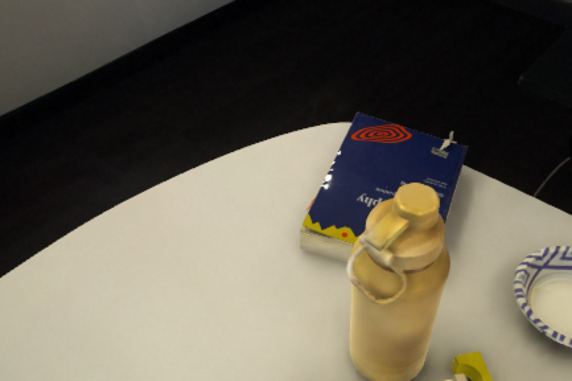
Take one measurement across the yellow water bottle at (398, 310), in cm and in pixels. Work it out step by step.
Physical span ≈ 8.7 cm
Edge pixels: (351, 297), (435, 320)
Span in pixels = √((435 - 351)² + (320 - 297)²) = 87 px
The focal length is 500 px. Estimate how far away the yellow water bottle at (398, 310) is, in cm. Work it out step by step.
Distance from the camera = focal length · physical span / span in pixels = 500 · 8.7 / 87 = 50.0 cm
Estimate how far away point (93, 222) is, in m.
0.767
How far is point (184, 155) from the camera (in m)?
1.996
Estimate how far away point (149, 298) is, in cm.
67.6
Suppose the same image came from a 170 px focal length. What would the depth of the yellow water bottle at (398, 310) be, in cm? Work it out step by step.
Distance from the camera = focal length · physical span / span in pixels = 170 · 8.7 / 87 = 17.0 cm
